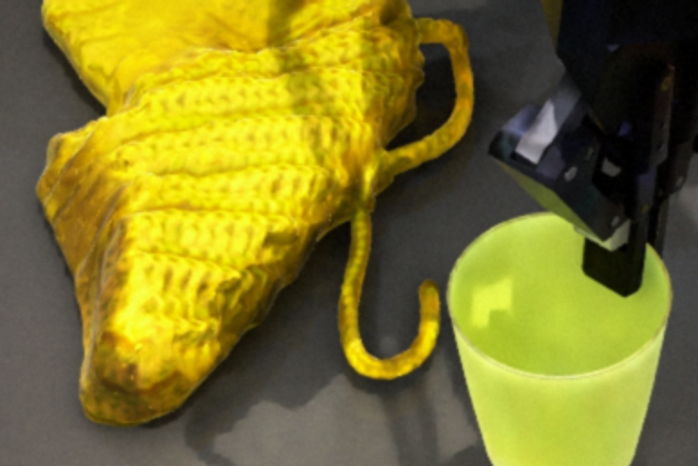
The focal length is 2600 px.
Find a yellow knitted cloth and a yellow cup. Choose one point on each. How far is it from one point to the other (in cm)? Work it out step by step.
Yellow knitted cloth: pixel (241, 150), depth: about 108.8 cm
Yellow cup: pixel (536, 403), depth: about 87.9 cm
Difference across the image: about 15.1 cm
Depth difference = 108.8 - 87.9 = 20.9 cm
Distance = sqrt(difference across the image^2 + depth difference^2) = sqrt(15.1^2 + 20.9^2) = 25.8 cm
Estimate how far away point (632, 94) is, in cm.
83.7
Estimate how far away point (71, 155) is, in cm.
111.4
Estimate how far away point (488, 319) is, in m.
0.934
